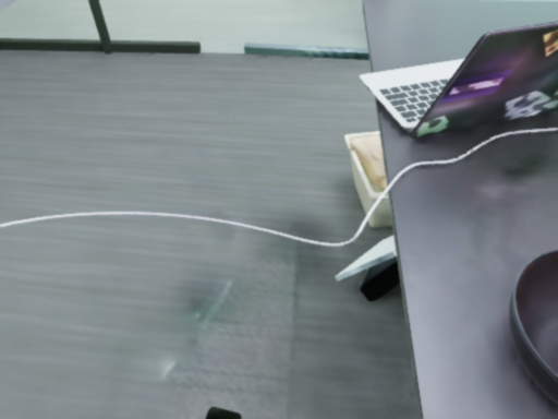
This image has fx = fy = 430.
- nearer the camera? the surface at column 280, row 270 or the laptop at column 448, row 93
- I'd say the laptop at column 448, row 93.
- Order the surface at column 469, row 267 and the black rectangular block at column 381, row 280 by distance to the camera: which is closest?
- The surface at column 469, row 267 is closer to the camera.
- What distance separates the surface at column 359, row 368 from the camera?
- Roughly 114.8 centimetres from the viewpoint.
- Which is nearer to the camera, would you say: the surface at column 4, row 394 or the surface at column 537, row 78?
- Pretty sure it's the surface at column 537, row 78.
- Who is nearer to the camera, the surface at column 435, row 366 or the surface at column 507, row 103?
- The surface at column 435, row 366 sits closer.
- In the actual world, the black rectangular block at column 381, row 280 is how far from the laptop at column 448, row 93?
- 76.7 centimetres
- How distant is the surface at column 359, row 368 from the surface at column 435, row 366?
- Close to 80.9 centimetres.
